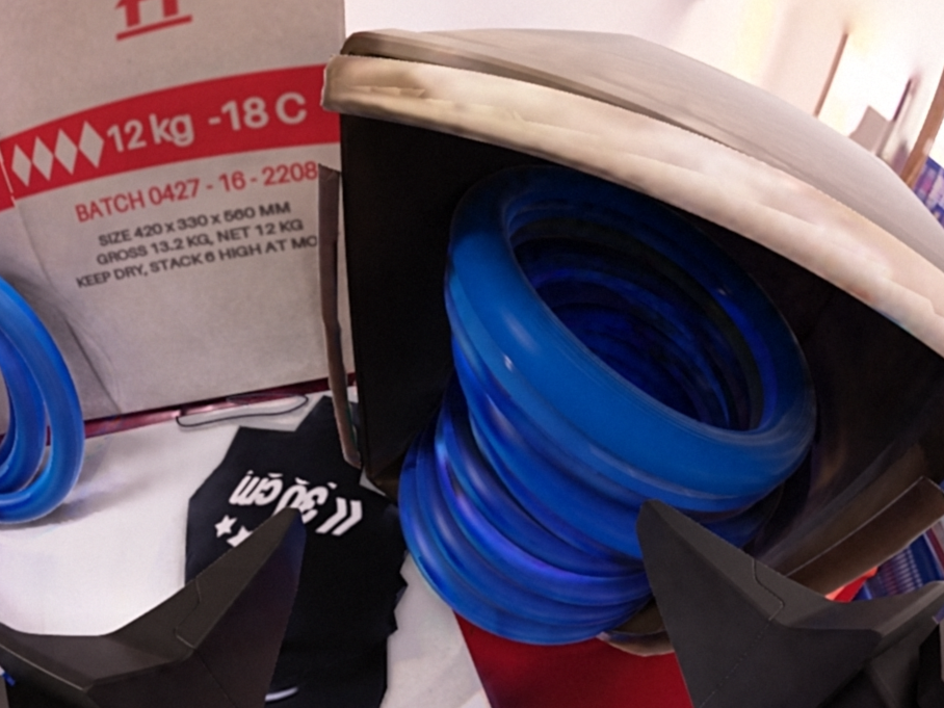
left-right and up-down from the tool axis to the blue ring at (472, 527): Right: 2.1 cm, down: 18.2 cm
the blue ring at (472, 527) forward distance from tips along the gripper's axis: 19.2 cm
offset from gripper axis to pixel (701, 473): Right: 11.1 cm, down: 3.9 cm
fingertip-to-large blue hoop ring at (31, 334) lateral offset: Left: 34.4 cm
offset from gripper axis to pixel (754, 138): Right: 11.5 cm, up: 10.7 cm
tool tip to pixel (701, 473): 13.3 cm
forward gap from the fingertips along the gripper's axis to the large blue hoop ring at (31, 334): 17.3 cm
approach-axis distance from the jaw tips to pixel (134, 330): 28.3 cm
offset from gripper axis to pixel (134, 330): Left: 31.1 cm, down: 4.4 cm
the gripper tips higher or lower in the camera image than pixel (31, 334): Lower
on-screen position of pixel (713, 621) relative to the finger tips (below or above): Below
